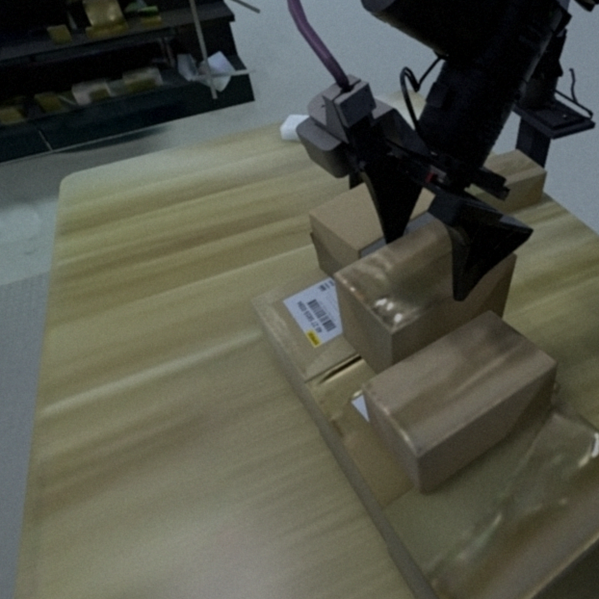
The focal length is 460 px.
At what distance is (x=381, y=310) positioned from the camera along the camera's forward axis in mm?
360

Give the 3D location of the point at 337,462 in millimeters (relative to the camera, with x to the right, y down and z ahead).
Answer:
(43, 167, 479)

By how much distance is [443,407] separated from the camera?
0.325 meters

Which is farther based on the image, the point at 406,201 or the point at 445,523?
the point at 406,201

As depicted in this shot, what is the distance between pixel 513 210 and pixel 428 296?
0.434 metres

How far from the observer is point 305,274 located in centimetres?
53.5

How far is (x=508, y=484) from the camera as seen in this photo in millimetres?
326

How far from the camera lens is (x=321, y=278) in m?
0.526

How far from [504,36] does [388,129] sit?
9.1cm

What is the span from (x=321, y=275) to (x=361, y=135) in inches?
11.31

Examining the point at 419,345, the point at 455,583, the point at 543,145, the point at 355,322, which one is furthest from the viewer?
the point at 543,145

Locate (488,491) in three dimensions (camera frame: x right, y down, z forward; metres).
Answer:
(0.141, 0.142, 0.327)

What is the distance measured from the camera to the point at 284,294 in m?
0.520

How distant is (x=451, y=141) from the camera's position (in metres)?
0.289

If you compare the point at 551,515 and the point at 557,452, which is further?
the point at 557,452

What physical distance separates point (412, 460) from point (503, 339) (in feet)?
0.408

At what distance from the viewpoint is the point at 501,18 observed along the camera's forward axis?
0.256m

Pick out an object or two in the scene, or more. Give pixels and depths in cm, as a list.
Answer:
- taped brown parcel [554, 459]: 33.0 cm
- small brown parcel [465, 402]: 32.4 cm
